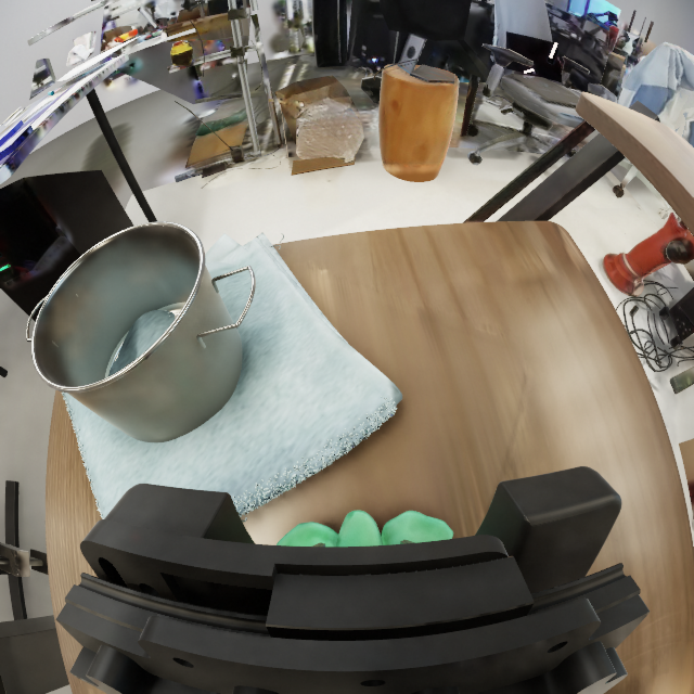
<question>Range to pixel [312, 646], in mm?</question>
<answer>Approximately 24 millimetres.</answer>
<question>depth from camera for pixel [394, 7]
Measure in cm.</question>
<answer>About 78.2 centimetres.</answer>
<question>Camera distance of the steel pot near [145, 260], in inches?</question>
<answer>It's 6.5 inches away.</answer>
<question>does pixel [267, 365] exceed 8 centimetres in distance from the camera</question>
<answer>Yes</answer>
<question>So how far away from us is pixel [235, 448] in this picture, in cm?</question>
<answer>I'd say 15.2 centimetres.</answer>
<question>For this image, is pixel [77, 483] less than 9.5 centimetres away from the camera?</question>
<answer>No</answer>
